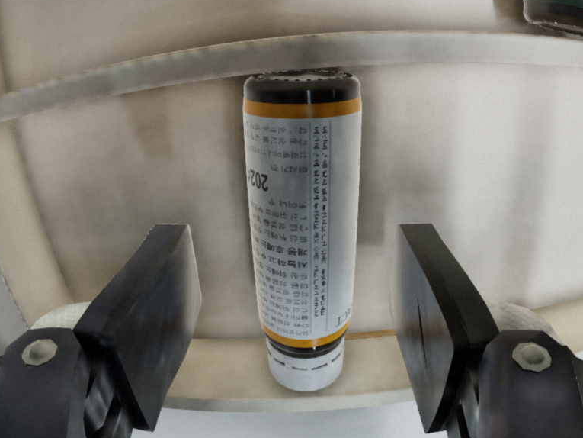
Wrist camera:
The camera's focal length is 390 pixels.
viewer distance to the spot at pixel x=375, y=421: 14 centimeters
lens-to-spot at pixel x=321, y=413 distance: 14 centimeters
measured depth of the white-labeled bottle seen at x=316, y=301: 8 centimeters
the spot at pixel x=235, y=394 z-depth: 10 centimeters
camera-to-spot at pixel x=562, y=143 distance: 9 centimeters
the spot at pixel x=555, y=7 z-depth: 6 centimeters
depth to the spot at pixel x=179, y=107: 9 centimeters
